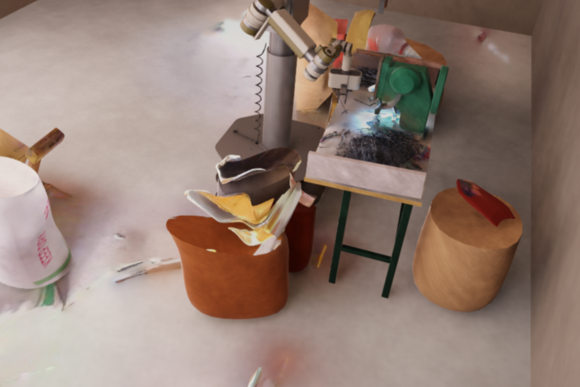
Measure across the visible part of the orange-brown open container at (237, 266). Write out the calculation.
True size ≈ 59.2 cm
Edges: (232, 193), (242, 318)
Size in the image = √((242 − 232)² + (318 − 193)²) = 125 px
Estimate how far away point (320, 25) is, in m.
4.299
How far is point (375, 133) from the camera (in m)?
2.654
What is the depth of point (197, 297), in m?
2.556
